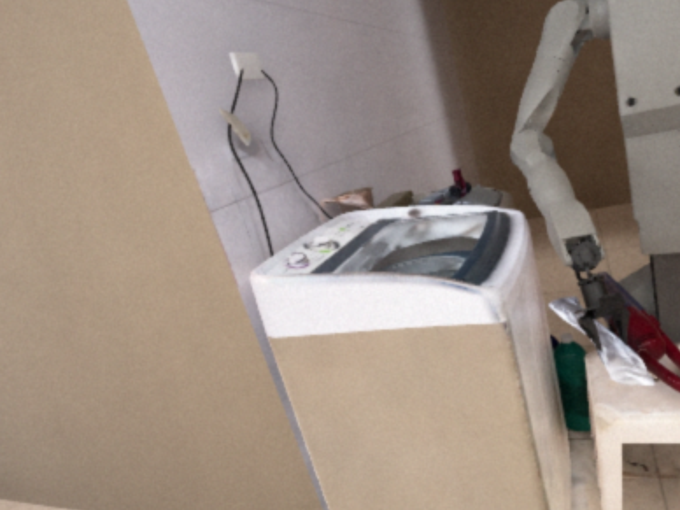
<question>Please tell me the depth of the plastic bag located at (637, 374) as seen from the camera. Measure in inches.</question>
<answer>Approx. 33.1 inches.</answer>
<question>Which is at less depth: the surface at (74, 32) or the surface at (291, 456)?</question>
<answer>The surface at (74, 32).</answer>
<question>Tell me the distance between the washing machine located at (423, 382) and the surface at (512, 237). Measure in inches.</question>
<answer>Approx. 18.0 inches.</answer>
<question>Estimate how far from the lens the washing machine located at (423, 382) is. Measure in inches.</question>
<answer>Approx. 39.6 inches.</answer>
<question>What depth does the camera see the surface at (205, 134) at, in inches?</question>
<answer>Approx. 48.9 inches.</answer>
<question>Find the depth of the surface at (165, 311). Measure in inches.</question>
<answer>Approx. 56.3 inches.</answer>
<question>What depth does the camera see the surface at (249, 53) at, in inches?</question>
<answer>Approx. 56.0 inches.</answer>
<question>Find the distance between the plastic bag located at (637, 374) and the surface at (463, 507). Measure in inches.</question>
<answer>Approx. 21.0 inches.</answer>
